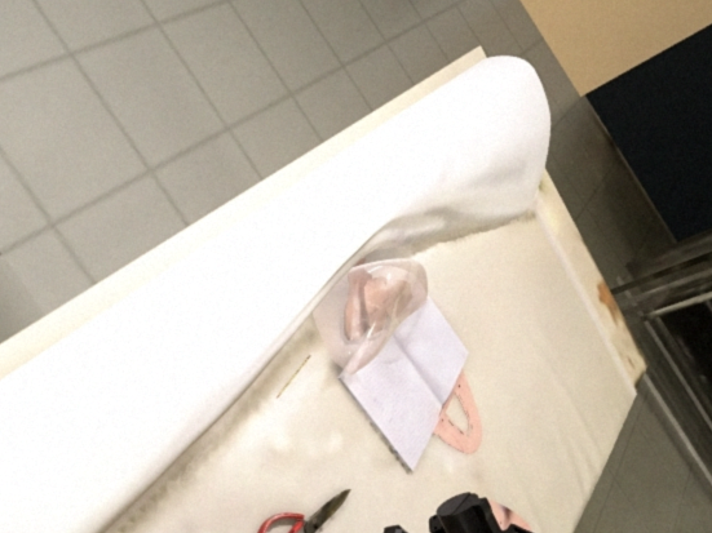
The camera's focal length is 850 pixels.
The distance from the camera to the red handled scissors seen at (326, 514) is 1.21 metres.
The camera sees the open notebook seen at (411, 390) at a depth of 1.46 metres.
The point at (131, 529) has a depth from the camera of 0.98 metres.
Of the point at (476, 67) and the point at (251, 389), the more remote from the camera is the point at (476, 67).
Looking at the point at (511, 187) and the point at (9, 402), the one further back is the point at (511, 187).
